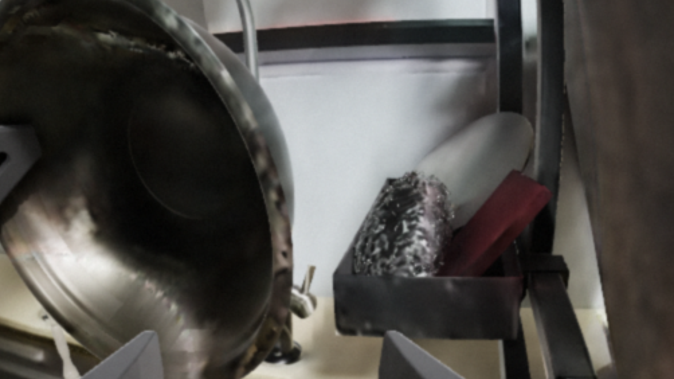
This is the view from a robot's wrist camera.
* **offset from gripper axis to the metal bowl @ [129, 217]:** left by 6.6 centimetres and down by 2.6 centimetres
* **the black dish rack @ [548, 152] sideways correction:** right by 14.3 centimetres
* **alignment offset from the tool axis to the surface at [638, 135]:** right by 15.5 centimetres and up by 2.4 centimetres
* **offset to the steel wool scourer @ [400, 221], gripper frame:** right by 6.9 centimetres, down by 4.8 centimetres and forward by 15.7 centimetres
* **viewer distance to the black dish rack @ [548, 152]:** 24.8 centimetres
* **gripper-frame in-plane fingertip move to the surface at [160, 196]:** left by 4.8 centimetres and down by 1.3 centimetres
